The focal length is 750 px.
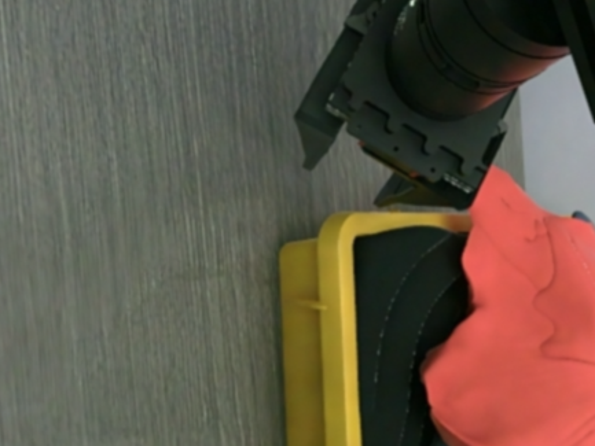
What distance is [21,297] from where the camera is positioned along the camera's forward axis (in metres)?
0.34

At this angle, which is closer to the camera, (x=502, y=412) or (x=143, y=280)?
(x=143, y=280)

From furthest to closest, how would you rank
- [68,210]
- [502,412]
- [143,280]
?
[502,412]
[143,280]
[68,210]

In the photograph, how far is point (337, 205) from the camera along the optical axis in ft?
1.69

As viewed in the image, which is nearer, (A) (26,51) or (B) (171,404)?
(A) (26,51)

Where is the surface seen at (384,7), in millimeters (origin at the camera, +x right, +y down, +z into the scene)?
(40, -99, 345)

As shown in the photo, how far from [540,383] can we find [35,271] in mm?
286

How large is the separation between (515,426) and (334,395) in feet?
0.35

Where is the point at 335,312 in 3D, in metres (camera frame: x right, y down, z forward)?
(0.021, 0.049, 0.414)

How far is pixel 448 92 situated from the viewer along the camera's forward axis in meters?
0.31

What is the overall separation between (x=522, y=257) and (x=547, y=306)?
0.04 meters

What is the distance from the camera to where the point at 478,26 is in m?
0.25

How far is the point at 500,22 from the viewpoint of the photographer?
0.788 feet

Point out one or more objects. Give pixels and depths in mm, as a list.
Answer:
- yellow bin (319,261): 421 mm
- red garment (548,291): 456 mm

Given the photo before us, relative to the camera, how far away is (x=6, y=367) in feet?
1.11

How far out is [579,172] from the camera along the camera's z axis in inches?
27.70

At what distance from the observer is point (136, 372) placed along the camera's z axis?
0.39m

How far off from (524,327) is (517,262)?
1.61 inches
